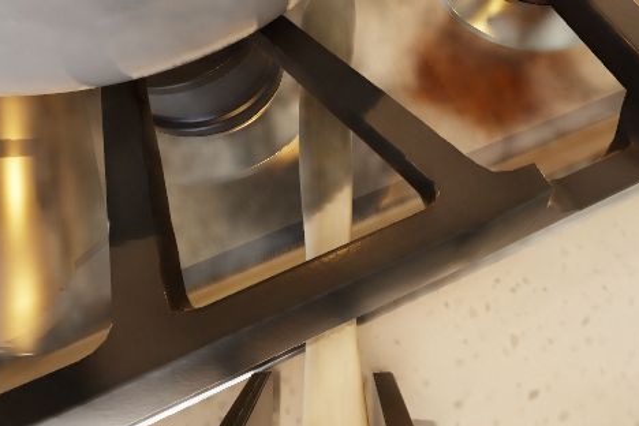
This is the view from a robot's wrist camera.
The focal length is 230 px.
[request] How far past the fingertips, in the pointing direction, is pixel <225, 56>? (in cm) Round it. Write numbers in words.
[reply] two centimetres
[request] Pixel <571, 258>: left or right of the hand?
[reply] right
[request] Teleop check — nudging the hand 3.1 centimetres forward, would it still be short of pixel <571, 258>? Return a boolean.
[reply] false
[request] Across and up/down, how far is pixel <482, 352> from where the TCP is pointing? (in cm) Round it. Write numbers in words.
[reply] right five centimetres, then up one centimetre
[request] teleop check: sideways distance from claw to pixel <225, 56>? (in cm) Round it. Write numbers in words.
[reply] left four centimetres
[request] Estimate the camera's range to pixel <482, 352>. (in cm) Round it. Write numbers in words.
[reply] eight centimetres
